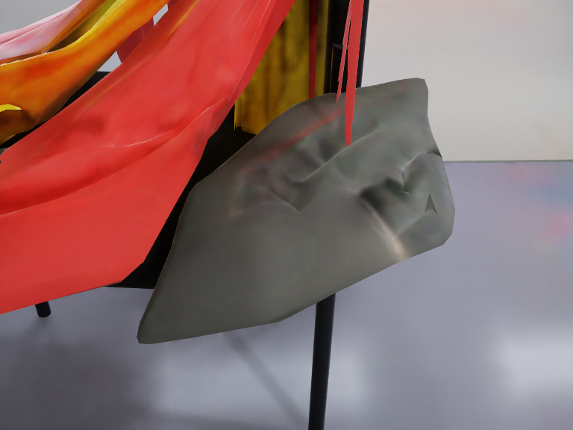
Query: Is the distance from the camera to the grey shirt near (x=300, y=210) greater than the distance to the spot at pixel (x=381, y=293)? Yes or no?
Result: no
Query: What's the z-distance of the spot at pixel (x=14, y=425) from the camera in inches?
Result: 34.8 inches
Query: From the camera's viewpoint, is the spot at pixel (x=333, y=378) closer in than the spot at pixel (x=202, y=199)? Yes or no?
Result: no
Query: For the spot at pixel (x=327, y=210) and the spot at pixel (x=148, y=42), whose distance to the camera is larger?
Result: the spot at pixel (x=148, y=42)
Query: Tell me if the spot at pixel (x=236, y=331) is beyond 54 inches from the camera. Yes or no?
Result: no
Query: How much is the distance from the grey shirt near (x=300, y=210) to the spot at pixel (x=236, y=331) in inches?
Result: 23.1 inches
